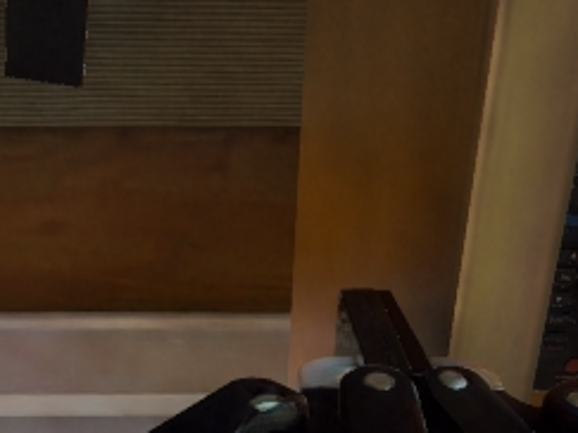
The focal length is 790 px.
Point (324, 105) and point (17, 224): which one is nearer to the camera?
point (324, 105)

Judging from the image, how far is point (96, 70) from point (514, 360)?
I get 73.1 cm.

Which one's nearer, point (96, 70) or point (514, 360)?
Looks like point (514, 360).

i need the depth for point (367, 310)
I'd say 15.7 cm.

Compute the depth of point (450, 191) in camera coordinates.
Estimated at 15.6 cm.

Depth estimate for point (110, 101), please.
It's roughly 83.6 cm from the lens.

Tell me the distance between point (110, 101) and point (324, 105).
The distance is about 58.9 cm.

